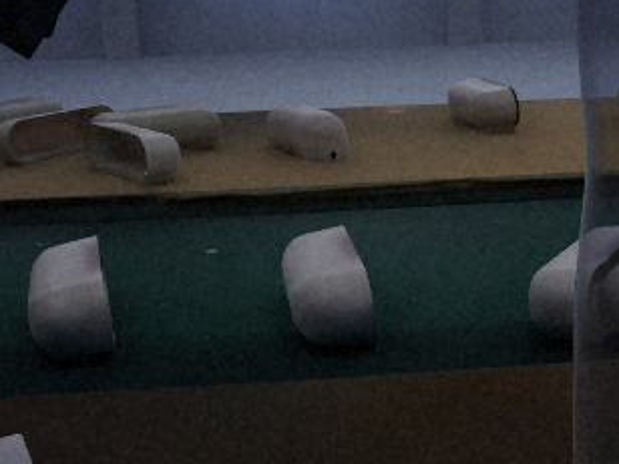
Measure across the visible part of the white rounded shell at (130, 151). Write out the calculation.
Real size ≈ 4.4 cm
Edges: (124, 180), (137, 126)
Size in the image = √((137 − 124)² + (180 − 126)²) = 56 px
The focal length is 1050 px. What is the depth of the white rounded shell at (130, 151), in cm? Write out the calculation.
Distance = focal length × real size ÷ size in the image = 1050 × 4.4 ÷ 56 = 82.5 cm
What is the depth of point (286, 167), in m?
0.814
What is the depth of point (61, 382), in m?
0.470
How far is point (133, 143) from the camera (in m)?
0.845
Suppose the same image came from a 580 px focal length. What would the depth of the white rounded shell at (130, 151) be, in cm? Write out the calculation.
Distance = focal length × real size ÷ size in the image = 580 × 4.4 ÷ 56 = 45.6 cm
